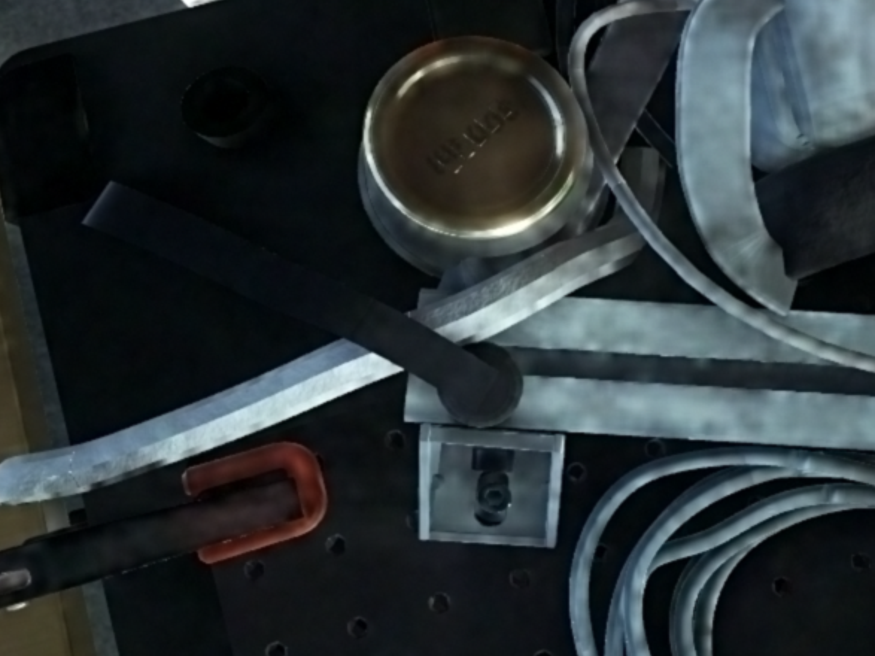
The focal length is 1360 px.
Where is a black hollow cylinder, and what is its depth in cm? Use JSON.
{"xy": [249, 128], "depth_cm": 43.0}
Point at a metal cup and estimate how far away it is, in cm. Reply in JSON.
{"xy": [433, 128], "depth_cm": 37.3}
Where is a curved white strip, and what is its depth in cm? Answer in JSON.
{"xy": [57, 479], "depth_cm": 40.9}
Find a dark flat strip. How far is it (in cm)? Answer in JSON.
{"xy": [181, 237], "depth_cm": 40.3}
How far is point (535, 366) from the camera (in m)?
0.40
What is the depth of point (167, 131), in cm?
44.5
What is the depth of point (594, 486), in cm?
42.0
